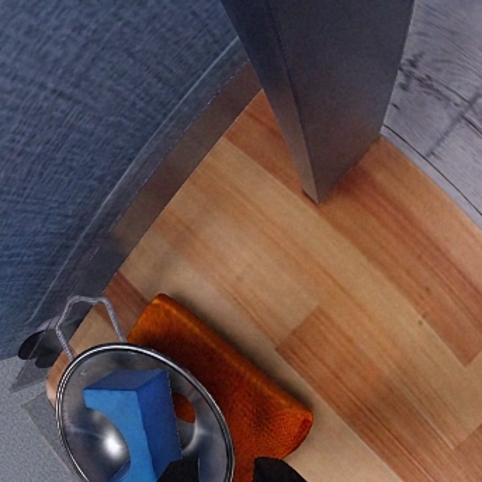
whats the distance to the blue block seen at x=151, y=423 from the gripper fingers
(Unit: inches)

1.5 inches

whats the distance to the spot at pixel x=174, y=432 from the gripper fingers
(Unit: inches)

1.4 inches

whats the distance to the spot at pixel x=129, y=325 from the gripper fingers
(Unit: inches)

3.8 inches

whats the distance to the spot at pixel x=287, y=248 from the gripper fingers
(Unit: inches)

4.1 inches

